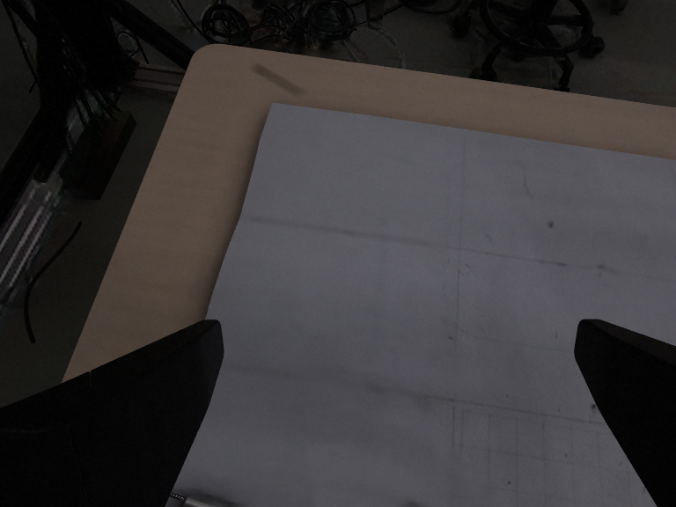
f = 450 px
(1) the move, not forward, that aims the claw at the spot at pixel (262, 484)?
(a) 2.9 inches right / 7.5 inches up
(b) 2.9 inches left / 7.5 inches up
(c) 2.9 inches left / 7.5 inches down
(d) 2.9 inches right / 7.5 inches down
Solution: c
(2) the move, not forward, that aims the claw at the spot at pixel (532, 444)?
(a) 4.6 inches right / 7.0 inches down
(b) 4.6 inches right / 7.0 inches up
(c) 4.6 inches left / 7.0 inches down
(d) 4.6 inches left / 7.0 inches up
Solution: a
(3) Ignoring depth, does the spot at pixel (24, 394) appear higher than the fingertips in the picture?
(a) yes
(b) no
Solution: b
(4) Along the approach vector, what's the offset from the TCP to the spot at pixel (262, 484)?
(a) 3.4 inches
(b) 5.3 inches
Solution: b
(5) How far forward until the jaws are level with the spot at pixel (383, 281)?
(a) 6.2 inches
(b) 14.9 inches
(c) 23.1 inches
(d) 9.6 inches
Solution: d
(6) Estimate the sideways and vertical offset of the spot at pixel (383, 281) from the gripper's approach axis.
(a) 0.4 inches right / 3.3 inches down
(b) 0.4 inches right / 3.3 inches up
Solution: a
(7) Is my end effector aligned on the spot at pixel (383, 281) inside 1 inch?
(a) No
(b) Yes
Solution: a
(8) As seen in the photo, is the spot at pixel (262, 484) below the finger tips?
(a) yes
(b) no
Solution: a
